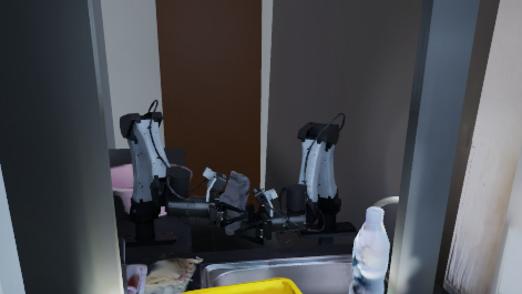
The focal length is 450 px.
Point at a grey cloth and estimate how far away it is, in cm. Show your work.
Location: (242, 183)
Edges: (231, 205), (241, 174)
Size in pixels = sqrt((241 - 231)^2 + (205 - 174)^2) = 33 px
Physical size: about 8.7 cm
Distance = focal length * physical size / size in pixels = 450 * 8.7 / 33 = 118.6 cm
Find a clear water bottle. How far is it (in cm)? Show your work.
Location: (372, 251)
Edges: (352, 272), (384, 276)
Size in pixels = sqrt((384 - 352)^2 + (276 - 272)^2) = 32 px
Physical size: about 5.6 cm
Distance = focal length * physical size / size in pixels = 450 * 5.6 / 32 = 78.8 cm
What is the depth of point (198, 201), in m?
1.16
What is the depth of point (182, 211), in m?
1.15
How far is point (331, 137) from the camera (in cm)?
132.8
